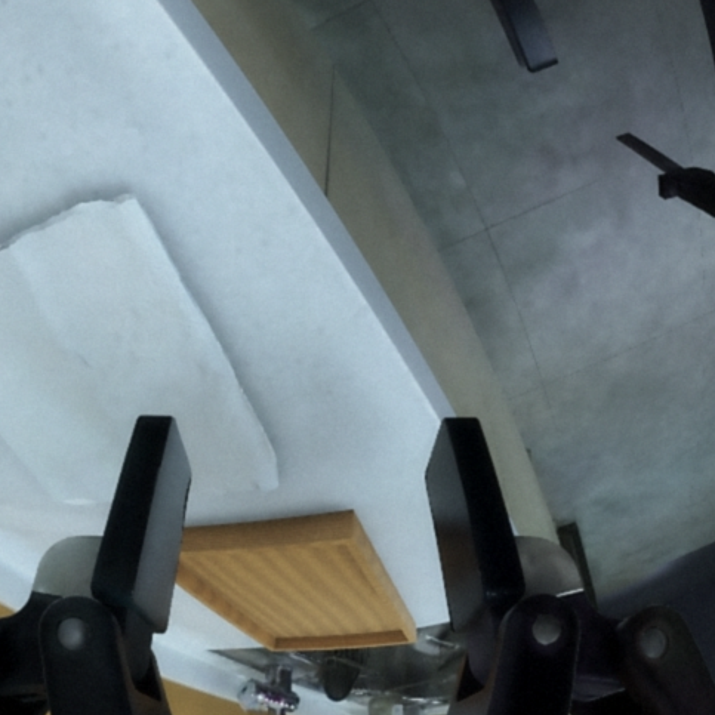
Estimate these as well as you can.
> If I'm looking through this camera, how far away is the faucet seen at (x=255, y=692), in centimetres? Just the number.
69.2
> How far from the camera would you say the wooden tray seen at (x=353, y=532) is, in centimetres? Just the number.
34.7
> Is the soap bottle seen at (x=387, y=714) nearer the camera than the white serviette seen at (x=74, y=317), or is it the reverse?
white serviette
